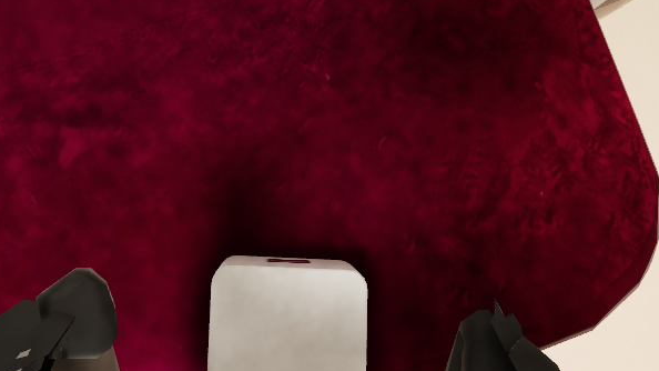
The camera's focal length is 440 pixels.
Operator: gripper axis vs the white charger: inside 10mm? Reply YES or NO.
Robot: NO
Operator: Work out how far the white charger is from the camera's viewpoint. Measure in millimetres. Number only.
Robot: 121
